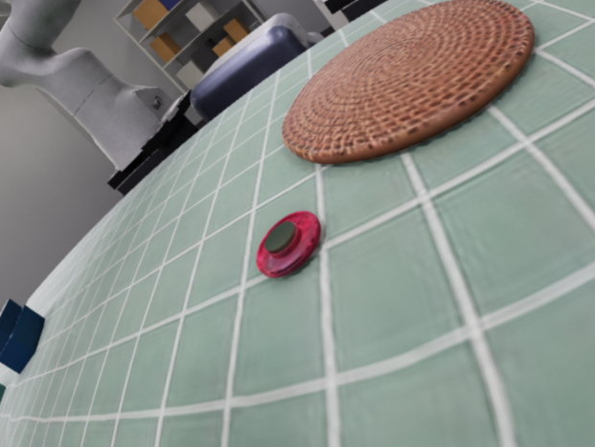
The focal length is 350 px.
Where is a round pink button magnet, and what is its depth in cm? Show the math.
Location: (302, 228)
Edge pixels: (260, 272), (316, 216)
Apparent span = √((316 − 260)² + (272 − 216)²) = 79 px
Actual span ≈ 2.9 cm
Distance from the camera = focal length × actual span / apparent span = 350 × 2.9 / 79 = 12.8 cm
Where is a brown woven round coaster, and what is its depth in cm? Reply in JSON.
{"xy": [425, 59], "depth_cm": 14.9}
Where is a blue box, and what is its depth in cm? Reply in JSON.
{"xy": [10, 346], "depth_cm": 28.6}
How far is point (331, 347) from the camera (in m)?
0.088
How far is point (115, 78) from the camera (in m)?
0.525
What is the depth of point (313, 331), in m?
0.096
